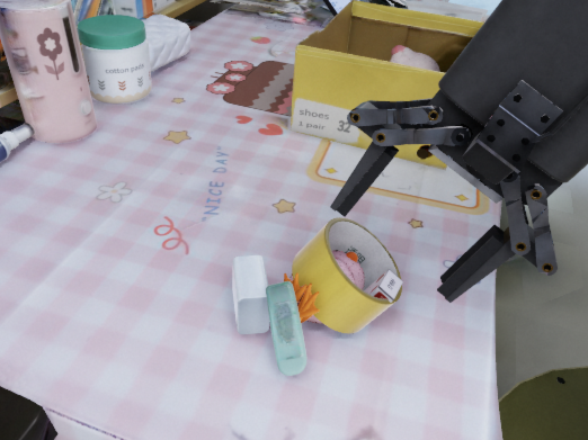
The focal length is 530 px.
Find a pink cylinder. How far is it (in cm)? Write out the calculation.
Position in the image: (41, 66)
Edges: (10, 72), (83, 57)
Size in pixels = √((83 − 10)² + (72 − 57)²) = 75 px
Physical size ≈ 8.2 cm
Distance from the camera = focal length × physical size / size in pixels = 530 × 8.2 / 75 = 57.9 cm
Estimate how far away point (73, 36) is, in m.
0.612
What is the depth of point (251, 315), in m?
0.418
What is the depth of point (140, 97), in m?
0.757
